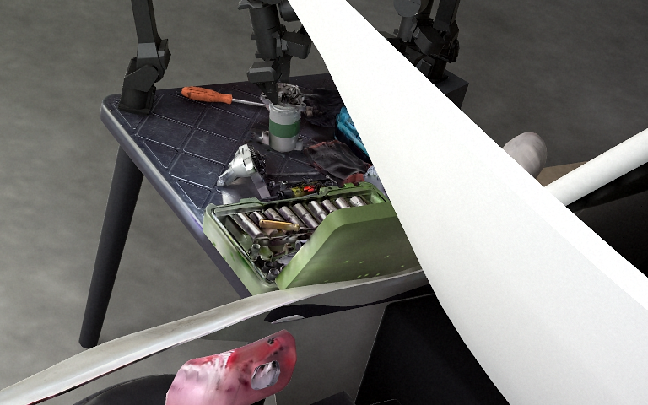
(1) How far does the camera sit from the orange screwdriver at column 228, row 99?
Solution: 3.38 m
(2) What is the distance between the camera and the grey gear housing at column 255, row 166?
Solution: 3.07 m
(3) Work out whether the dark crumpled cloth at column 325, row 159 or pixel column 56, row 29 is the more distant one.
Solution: Pixel column 56, row 29
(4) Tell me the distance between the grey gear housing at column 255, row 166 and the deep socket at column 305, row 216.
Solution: 0.15 m
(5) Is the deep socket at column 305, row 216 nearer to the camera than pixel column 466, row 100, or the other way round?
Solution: The deep socket at column 305, row 216
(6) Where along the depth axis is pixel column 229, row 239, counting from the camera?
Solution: 2.89 m
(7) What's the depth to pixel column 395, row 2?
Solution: 3.18 m
